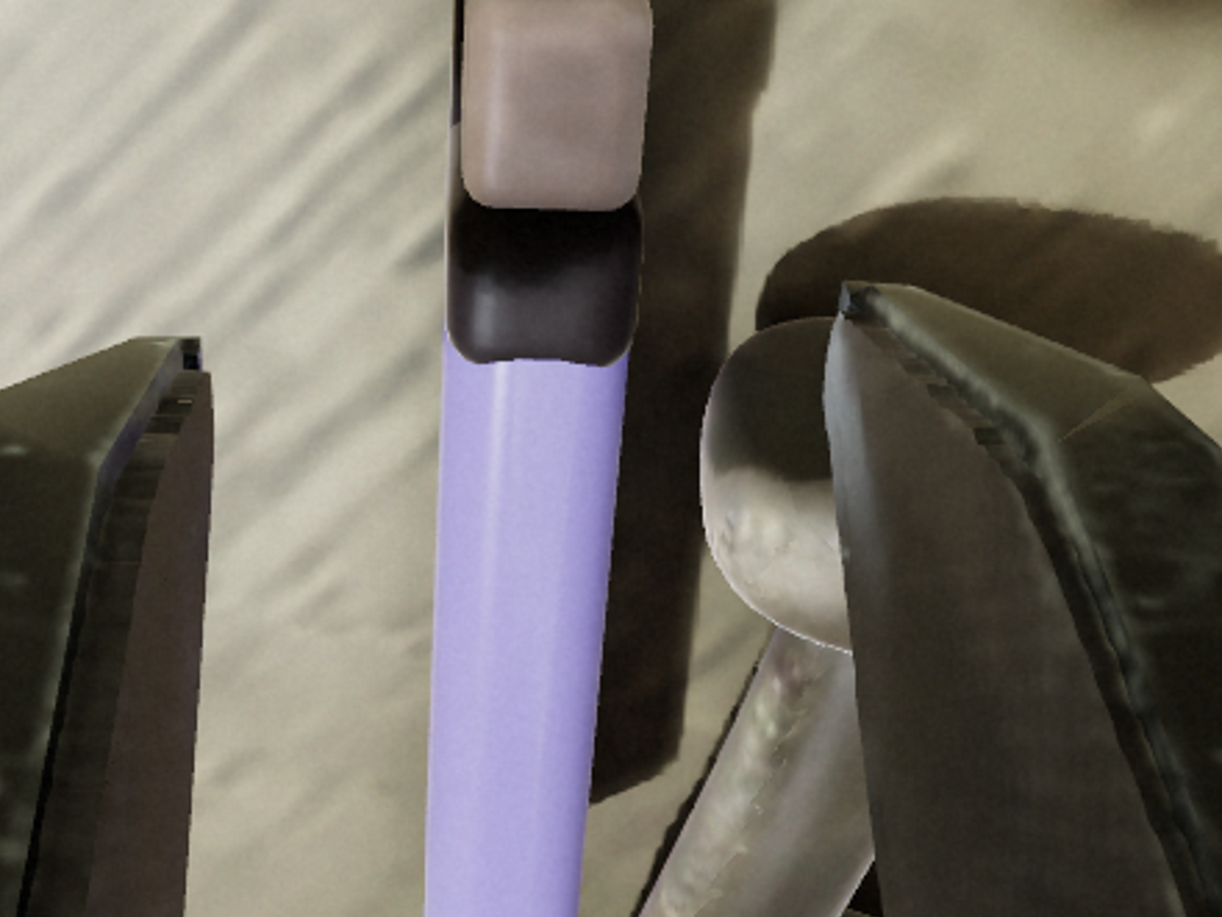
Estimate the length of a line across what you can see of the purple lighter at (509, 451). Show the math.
Actual size ≈ 1.1 cm
Edge pixels: (439, 449), (618, 456)
Size in the image = sqrt((618 - 439)^2 + (456 - 449)^2) = 179 px
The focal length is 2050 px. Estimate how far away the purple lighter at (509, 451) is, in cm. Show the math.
Depth = focal length * actual size / size in the image = 2050 * 1.1 / 179 = 12.6 cm
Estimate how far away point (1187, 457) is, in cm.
7.2
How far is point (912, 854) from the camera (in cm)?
8.4
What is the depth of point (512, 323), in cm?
11.8
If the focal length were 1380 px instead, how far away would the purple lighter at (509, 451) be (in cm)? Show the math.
Depth = focal length * actual size / size in the image = 1380 * 1.1 / 179 = 8.5 cm
